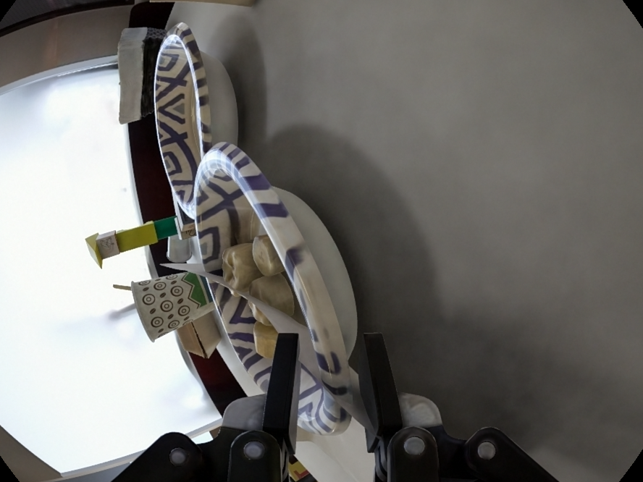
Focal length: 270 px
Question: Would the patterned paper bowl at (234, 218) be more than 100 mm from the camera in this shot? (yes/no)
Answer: yes

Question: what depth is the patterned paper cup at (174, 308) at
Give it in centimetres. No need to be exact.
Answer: roughly 29 cm

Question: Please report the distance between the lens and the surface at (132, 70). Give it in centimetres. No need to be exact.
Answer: roughly 26 cm

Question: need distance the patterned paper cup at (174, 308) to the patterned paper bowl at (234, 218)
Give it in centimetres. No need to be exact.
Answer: roughly 21 cm

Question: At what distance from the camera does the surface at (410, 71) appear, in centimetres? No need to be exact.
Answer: roughly 6 cm

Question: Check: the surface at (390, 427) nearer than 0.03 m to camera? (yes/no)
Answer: no

